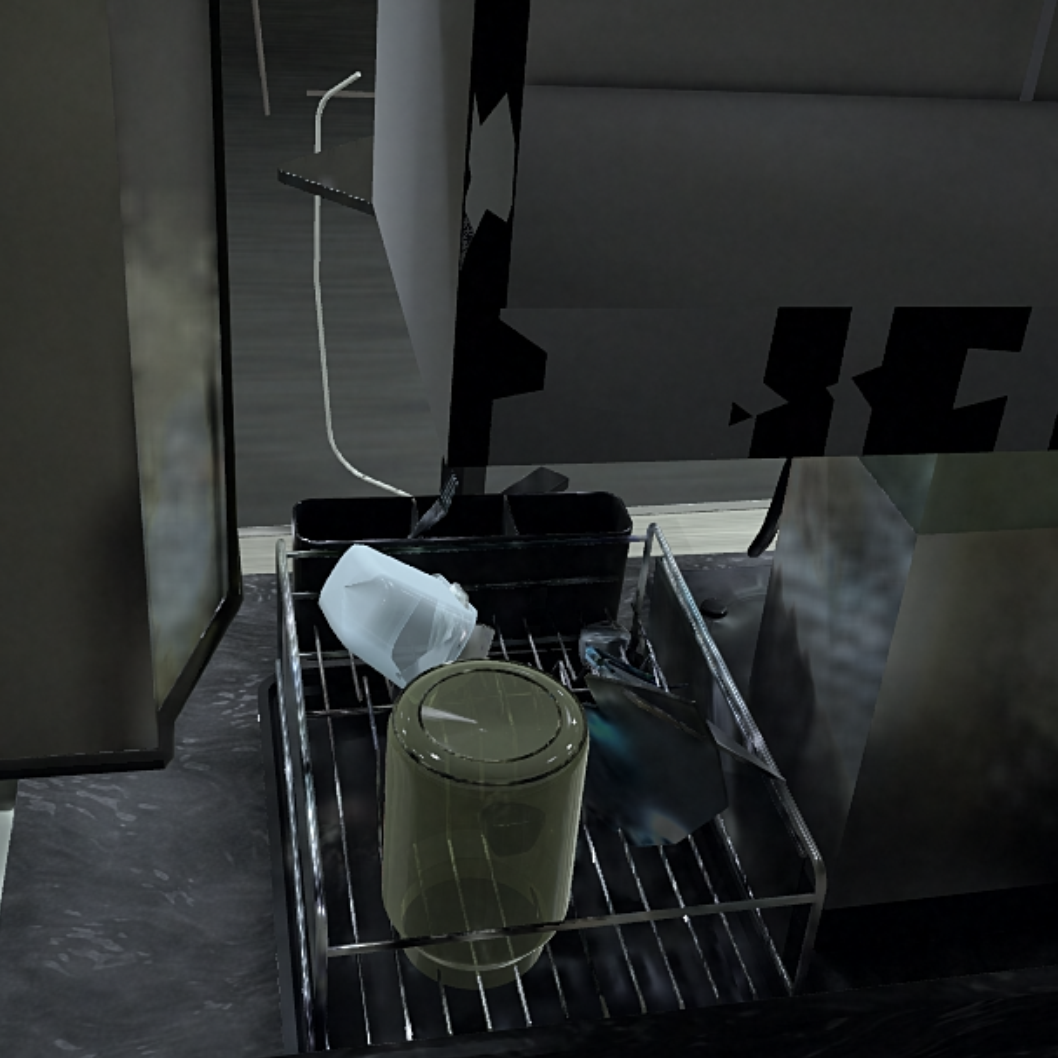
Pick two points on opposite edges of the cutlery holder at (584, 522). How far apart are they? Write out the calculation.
True size ≈ 26.1 cm
Edges: (293, 525), (627, 511)
Size in pixels = sqrt((627 - 293)^2 + (525 - 511)^2) = 334 px
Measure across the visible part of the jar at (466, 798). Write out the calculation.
True size ≈ 10.9 cm
Edges: (385, 796), (582, 802)
Size in pixels = sqrt((582 - 385)^2 + (802 - 796)^2) = 197 px
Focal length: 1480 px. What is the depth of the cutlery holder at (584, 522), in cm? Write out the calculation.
Depth = focal length * true size / size in pixels = 1480 * 26.1 / 334 = 115.7 cm
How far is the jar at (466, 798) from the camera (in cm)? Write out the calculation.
Depth = focal length * true size / size in pixels = 1480 * 10.9 / 197 = 81.9 cm
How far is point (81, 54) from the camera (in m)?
0.478
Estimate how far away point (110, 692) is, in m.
0.608
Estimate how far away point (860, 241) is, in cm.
65.6
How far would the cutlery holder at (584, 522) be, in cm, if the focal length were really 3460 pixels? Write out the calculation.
Depth = focal length * true size / size in pixels = 3460 * 26.1 / 334 = 270.4 cm
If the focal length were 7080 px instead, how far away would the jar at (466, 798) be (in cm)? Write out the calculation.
Depth = focal length * true size / size in pixels = 7080 * 10.9 / 197 = 391.7 cm
